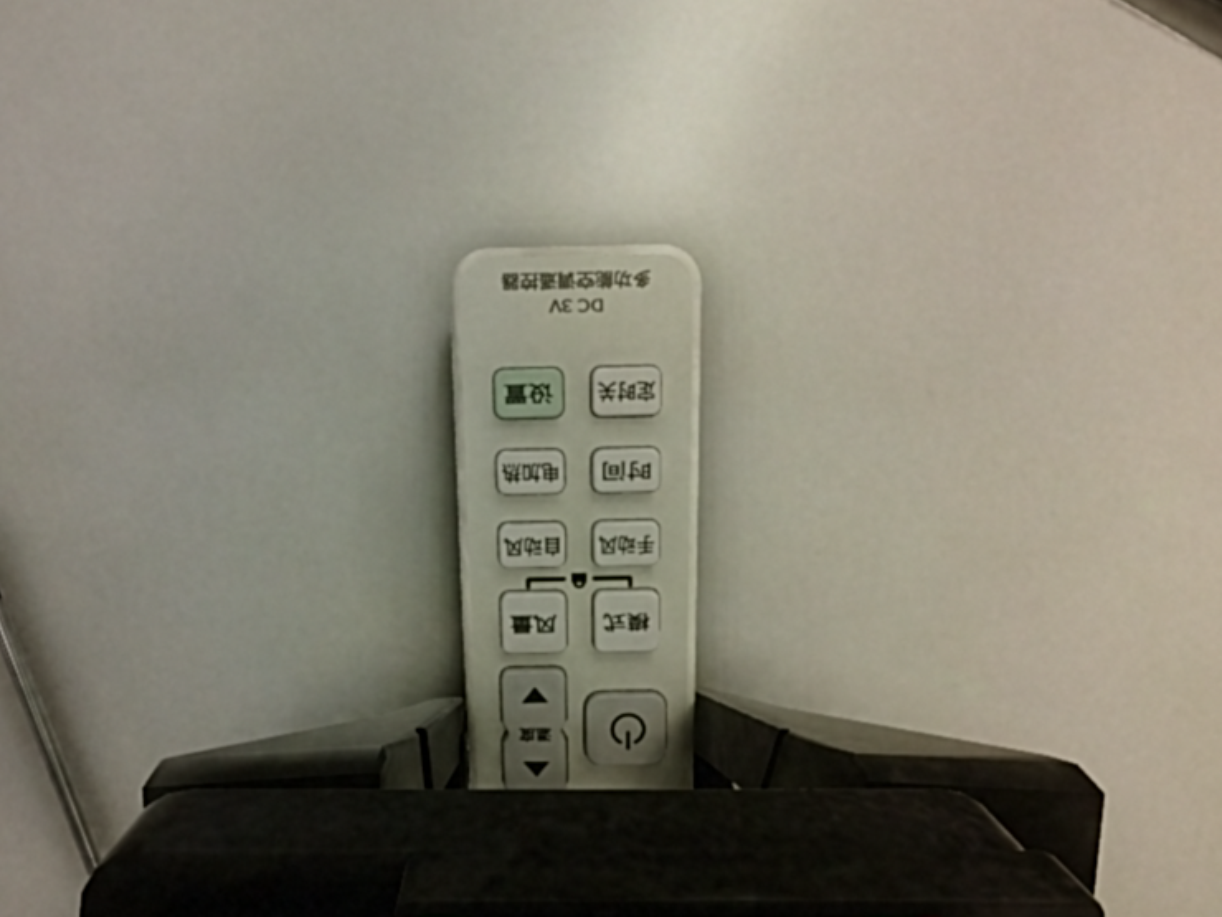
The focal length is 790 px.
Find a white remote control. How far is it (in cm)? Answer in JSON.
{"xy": [588, 379], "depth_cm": 11.2}
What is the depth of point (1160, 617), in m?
0.141
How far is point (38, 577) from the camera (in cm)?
14.3
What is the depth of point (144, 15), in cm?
12.8
